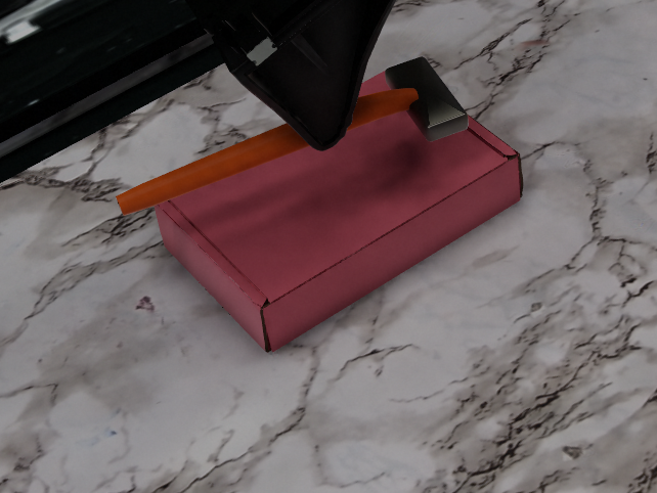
Prompt: Tell me if the point at column 252, row 290 is beyond 80 centimetres from the camera. Write 1 for yes and 0 for no.
Response: 0

Prompt: In this picture, how far from the camera is the point at column 418, row 211? Report lengths in centimeters. Roughly is fine. Spell it out.
Response: sixty centimetres

Prompt: Farther one, the point at column 79, row 125 or the point at column 487, row 169?
Response: the point at column 79, row 125

